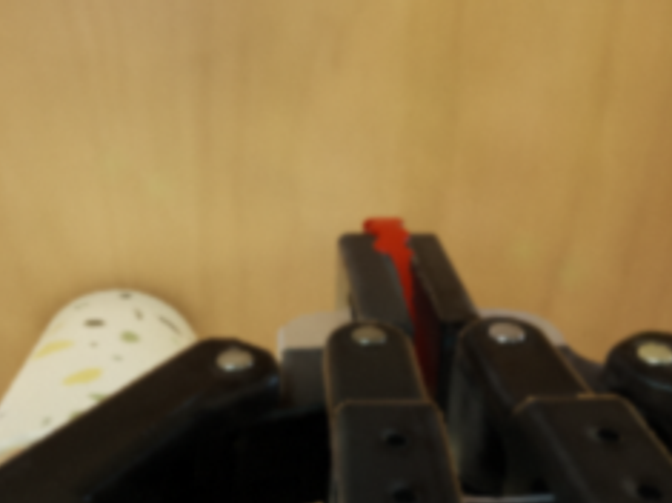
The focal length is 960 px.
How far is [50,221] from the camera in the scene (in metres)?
0.318

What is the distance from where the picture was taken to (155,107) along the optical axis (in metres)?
0.307

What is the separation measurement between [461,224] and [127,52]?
0.128 metres

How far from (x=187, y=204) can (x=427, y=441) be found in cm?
23.3

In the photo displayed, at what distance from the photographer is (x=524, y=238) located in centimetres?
34.1

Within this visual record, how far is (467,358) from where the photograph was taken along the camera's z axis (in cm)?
12.7

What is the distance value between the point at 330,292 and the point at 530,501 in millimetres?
239

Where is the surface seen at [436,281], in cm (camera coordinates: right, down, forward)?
(1.5, 0.5, 15.0)

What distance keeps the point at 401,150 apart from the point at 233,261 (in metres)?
0.070

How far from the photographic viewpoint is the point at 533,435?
0.105m

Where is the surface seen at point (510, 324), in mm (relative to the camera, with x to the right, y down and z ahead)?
(23, 10, 131)

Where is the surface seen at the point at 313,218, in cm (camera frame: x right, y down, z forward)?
(-0.8, -1.1, 32.9)

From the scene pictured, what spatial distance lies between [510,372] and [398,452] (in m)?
0.029

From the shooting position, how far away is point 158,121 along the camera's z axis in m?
0.309

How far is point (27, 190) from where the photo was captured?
31.3 cm

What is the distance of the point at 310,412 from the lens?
121mm

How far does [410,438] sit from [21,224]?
24.8 centimetres

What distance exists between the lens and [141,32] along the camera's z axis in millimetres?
297
